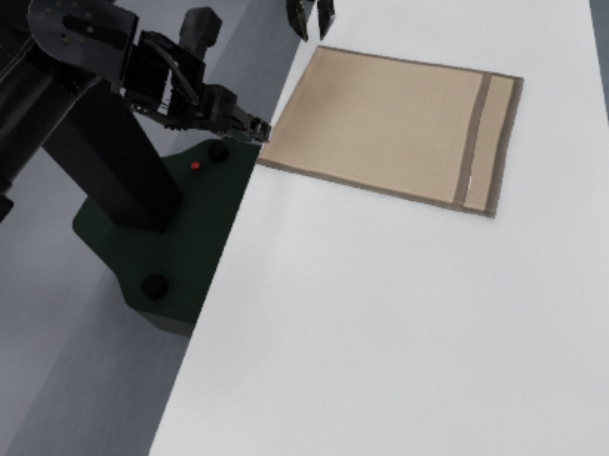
| the beige towel @ (332, 131) - width | 40.9 cm |
| the beige towel @ (332, 131) camera depth | 82.0 cm |
